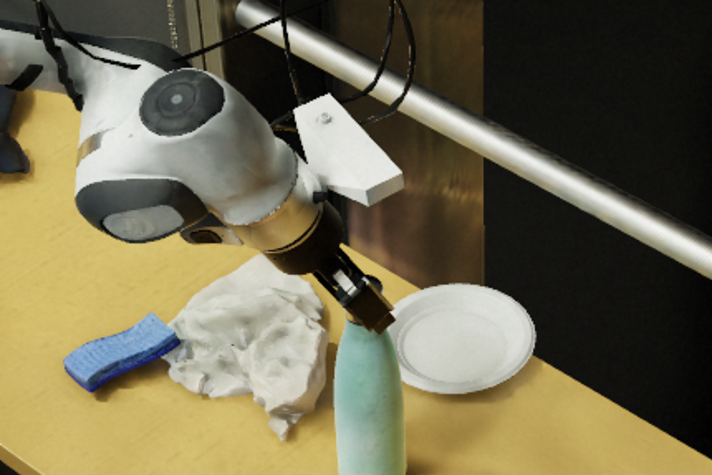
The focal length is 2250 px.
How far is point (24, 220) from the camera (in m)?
2.567
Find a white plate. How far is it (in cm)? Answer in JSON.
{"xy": [474, 346], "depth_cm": 242.1}
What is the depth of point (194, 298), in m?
2.448
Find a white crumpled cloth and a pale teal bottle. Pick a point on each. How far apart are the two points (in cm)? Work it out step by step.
White crumpled cloth: at (260, 338), depth ≈ 234.7 cm
Pale teal bottle: at (360, 406), depth ≈ 216.1 cm
Difference in the image plane ≈ 13.3 cm
Depth difference = 234.7 - 216.1 = 18.6 cm
Distance = sqrt(difference in the image plane^2 + depth difference^2) = sqrt(13.3^2 + 18.6^2) = 22.9 cm
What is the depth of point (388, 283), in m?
2.496
